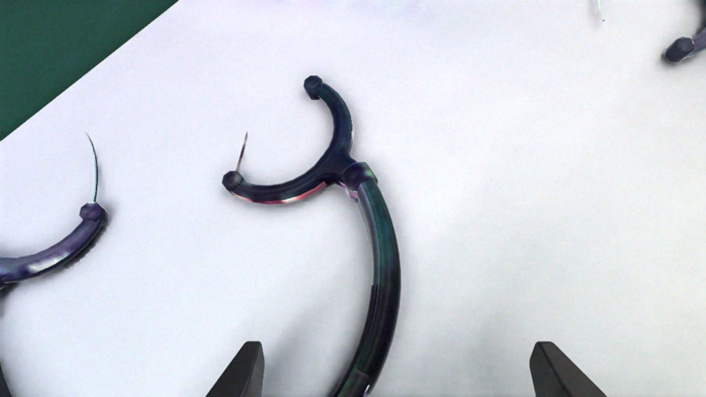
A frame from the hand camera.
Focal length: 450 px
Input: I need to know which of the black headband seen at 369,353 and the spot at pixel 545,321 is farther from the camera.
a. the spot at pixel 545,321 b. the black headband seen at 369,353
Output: a
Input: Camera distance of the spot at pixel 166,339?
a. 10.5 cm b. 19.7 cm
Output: b
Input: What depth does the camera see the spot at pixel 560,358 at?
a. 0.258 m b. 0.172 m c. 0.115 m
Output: c
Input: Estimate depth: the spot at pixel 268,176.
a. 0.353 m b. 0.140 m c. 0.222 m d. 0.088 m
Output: c
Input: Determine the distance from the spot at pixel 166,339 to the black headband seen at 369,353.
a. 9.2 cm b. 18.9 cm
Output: a
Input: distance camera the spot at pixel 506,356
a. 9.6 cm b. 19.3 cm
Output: b
